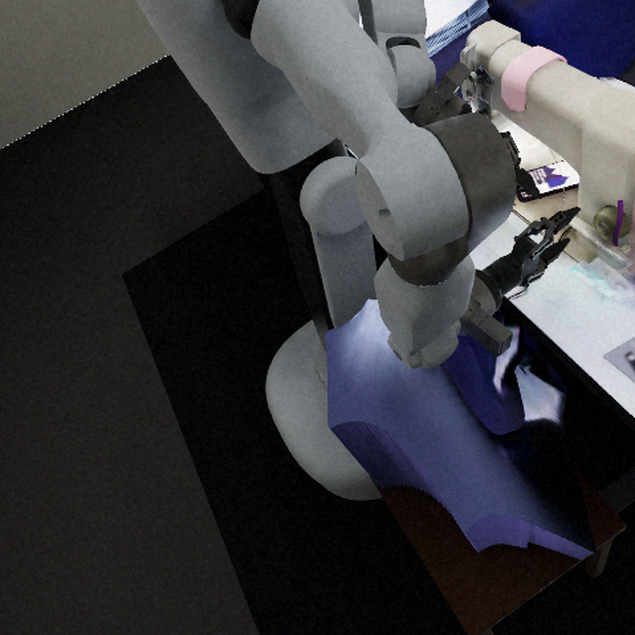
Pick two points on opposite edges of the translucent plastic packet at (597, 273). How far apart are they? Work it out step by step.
Physical span ≈ 10.4 cm
Endpoints: (580, 261), (629, 296)
Span in pixels = √((629 − 580)² + (296 − 261)²) = 60 px
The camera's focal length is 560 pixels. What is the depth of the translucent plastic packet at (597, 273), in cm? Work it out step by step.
Distance from the camera = focal length × physical span / span in pixels = 560 × 10.4 / 60 = 97.1 cm
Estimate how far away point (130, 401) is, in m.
2.061
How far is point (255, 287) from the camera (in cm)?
222.0
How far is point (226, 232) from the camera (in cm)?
246.2
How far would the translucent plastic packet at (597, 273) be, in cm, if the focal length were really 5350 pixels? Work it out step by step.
Distance from the camera = focal length × physical span / span in pixels = 5350 × 10.4 / 60 = 927.3 cm
